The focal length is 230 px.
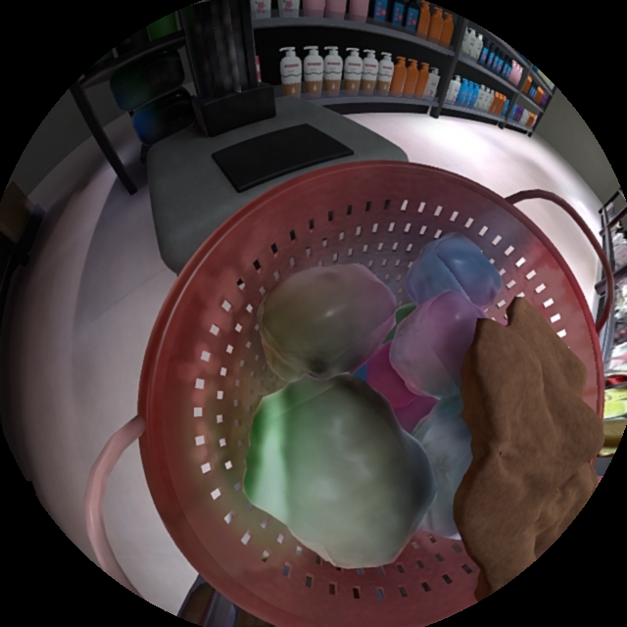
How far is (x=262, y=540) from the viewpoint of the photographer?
9.0 cm

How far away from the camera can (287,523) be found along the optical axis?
2.90 inches

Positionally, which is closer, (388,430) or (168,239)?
(388,430)

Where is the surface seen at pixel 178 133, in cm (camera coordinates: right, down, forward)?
(-33.4, -44.6, 37.4)

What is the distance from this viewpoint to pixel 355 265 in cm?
17.8

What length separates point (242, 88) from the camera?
0.929ft

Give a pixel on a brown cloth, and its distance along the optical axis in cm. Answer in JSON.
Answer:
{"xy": [516, 400], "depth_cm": 5.1}

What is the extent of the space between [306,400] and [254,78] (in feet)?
1.750

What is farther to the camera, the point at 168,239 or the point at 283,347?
the point at 168,239

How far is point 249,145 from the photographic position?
30.8cm

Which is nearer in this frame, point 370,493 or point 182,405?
point 370,493

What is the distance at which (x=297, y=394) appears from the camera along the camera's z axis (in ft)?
0.348

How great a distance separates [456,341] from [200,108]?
0.538 m

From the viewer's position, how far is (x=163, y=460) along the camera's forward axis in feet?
0.238

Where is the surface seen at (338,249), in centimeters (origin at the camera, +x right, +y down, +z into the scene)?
(2.3, -6.0, 20.6)

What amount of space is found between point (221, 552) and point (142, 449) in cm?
6.5

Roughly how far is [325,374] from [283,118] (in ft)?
1.712

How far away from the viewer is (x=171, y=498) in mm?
65
